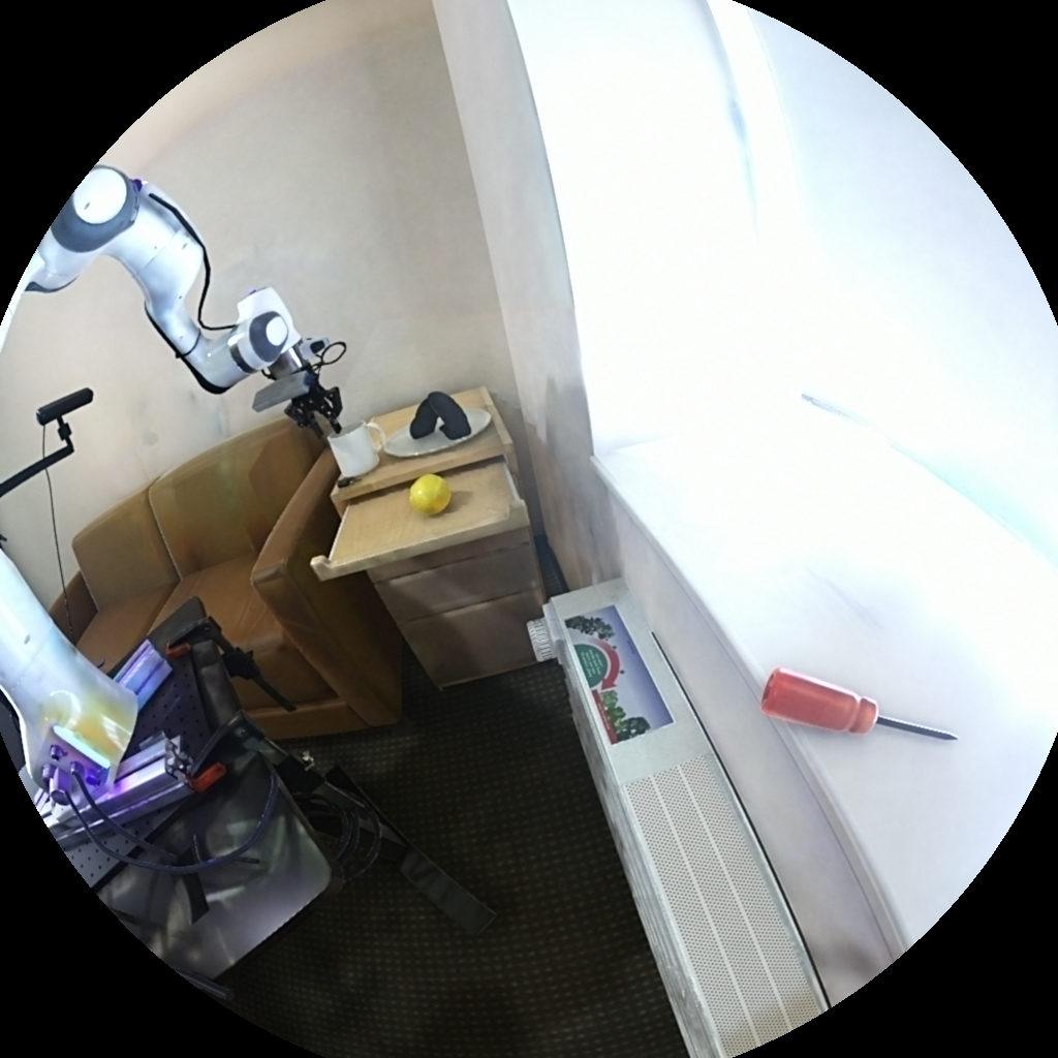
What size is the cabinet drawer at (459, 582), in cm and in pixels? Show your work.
True span ~ 38.2 cm
Edges: (384, 603), (534, 563)
Span in pixels = sqrt((534 - 384)**2 + (603 - 563)**2) = 155 px
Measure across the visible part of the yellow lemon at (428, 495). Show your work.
True span ~ 6.9 cm
Edges: (415, 509), (444, 480)
Span in pixels = sqrt((444 - 415)**2 + (509 - 480)**2) = 41 px
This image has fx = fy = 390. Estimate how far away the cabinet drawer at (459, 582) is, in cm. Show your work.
Distance from the camera = focal length * true span / span in pixels = 390 * 38.2 / 155 = 96.1 cm
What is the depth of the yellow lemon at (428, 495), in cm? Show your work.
Distance from the camera = focal length * true span / span in pixels = 390 * 6.9 / 41 = 65.6 cm
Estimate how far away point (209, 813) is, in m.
0.22
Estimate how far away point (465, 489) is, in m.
0.73
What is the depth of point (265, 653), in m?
0.74
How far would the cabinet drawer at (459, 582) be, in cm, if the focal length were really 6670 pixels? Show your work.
Distance from the camera = focal length * true span / span in pixels = 6670 * 38.2 / 155 = 1643.8 cm
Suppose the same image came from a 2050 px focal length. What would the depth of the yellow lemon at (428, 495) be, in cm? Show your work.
Distance from the camera = focal length * true span / span in pixels = 2050 * 6.9 / 41 = 345.0 cm
